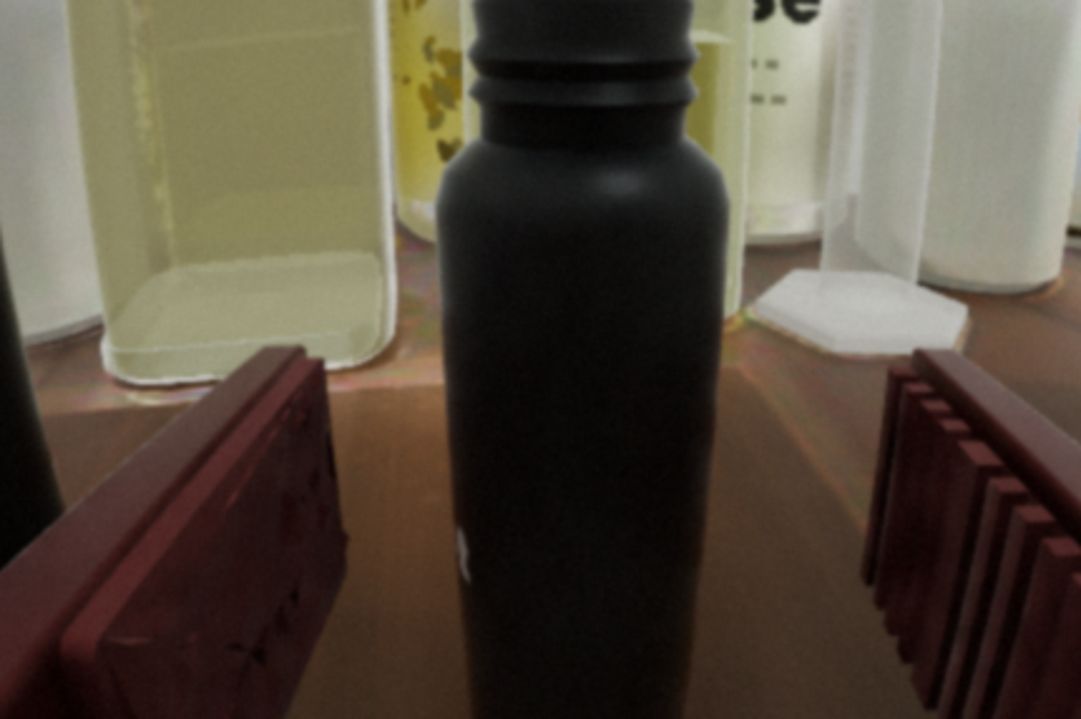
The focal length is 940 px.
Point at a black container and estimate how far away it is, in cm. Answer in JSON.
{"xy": [624, 225], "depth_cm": 6.2}
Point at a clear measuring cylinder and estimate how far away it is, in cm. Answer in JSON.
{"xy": [871, 212], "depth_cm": 23.0}
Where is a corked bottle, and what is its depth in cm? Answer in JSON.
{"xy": [247, 212], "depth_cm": 20.0}
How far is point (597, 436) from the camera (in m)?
0.069
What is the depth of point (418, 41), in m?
0.285
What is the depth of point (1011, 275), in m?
0.269
